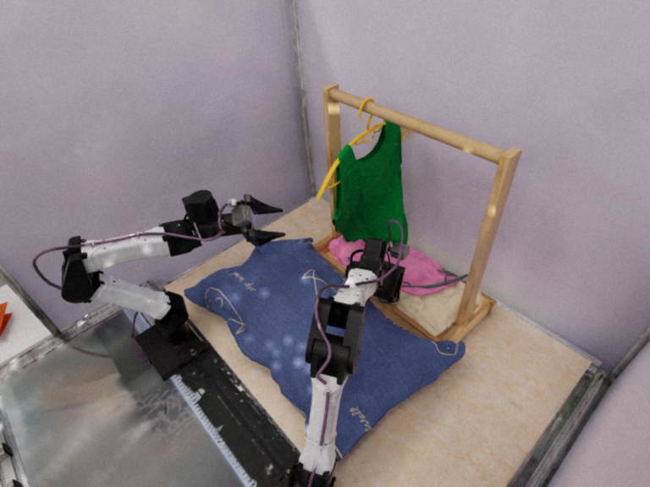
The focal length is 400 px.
[request] Please report the distance between the lens and the spot at (538, 282).
[reply] 111.9 cm.
[request] Which one is closer to the lens, the spot at (307, 52) or the wooden clothes rack at (507, 172), in this image?
[reply] The wooden clothes rack at (507, 172).
[request] What's the camera's distance to the spot at (123, 290)?
[reply] 98.5 cm.
[request] How far does the camera sit from the spot at (127, 431)?
[reply] 101.0 cm.
[request] What's the depth of the spot at (123, 423) in this frame?
[reply] 102.7 cm.
[request] Find the distance between the spot at (452, 233) and the camera.
[reply] 127.4 cm.
[request] Can you measure the spot at (538, 282) to the wooden clothes rack at (507, 172)?
[reply] 48.8 cm.
